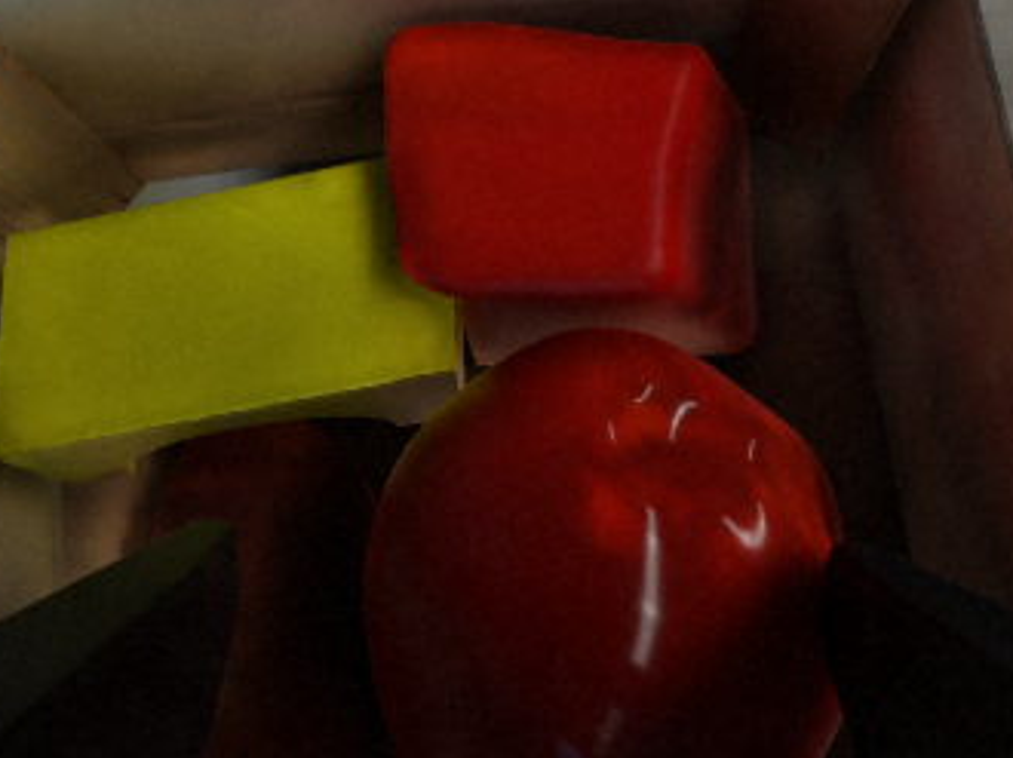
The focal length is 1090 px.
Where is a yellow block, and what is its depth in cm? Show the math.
Location: (320, 320)
Edge pixels: (191, 196), (233, 429)
Size in the image = √((233 - 191)² + (429 - 196)²) = 237 px
Real size ≈ 3.1 cm
Depth = focal length · real size / size in the image = 1090 · 3.1 / 237 = 14.3 cm
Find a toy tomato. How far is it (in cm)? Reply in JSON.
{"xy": [606, 618], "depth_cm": 10.5}
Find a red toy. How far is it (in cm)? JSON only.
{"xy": [529, 154], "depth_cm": 13.0}
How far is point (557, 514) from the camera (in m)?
0.109
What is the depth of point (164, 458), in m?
0.167
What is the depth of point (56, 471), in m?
0.155
